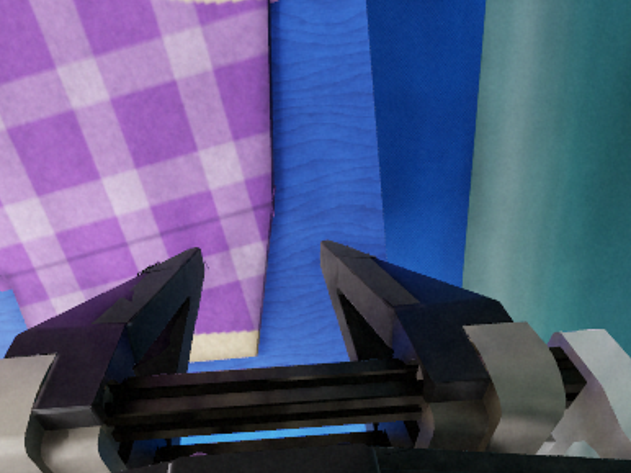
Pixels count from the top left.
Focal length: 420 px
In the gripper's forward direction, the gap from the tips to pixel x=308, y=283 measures 0.008 m.
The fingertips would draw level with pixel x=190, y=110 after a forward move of 0.029 m.
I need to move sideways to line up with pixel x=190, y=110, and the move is 0.024 m to the left.
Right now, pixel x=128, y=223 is 0.055 m from the gripper tips.
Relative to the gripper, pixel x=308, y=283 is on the right.
